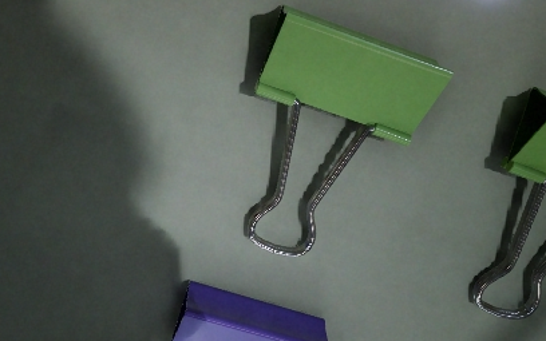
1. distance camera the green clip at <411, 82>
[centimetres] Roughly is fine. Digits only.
11
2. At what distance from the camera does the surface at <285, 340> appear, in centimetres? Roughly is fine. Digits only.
12
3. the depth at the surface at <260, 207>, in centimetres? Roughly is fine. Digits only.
13
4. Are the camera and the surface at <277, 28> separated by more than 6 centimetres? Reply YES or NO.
YES.
